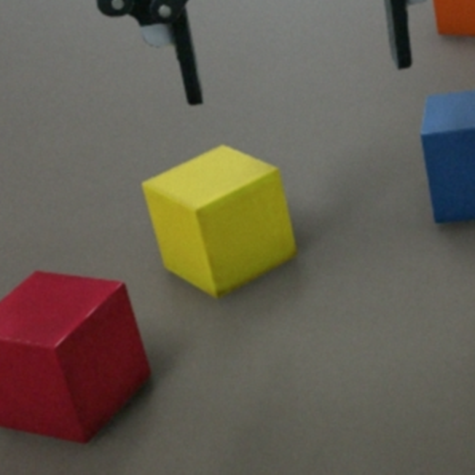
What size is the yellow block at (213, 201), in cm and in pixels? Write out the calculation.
Physical size ≈ 6.8 cm
Endpoints: (193, 158), (251, 280)
Apparent size = √((251 - 193)² + (280 - 158)²) = 135 px
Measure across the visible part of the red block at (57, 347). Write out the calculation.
Physical size ≈ 7.7 cm
Endpoints: (30, 274), (92, 438)
Apparent size = √((92 - 30)² + (438 - 274)²) = 175 px
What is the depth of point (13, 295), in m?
0.504
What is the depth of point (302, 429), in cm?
46.9
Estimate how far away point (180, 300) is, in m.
0.572
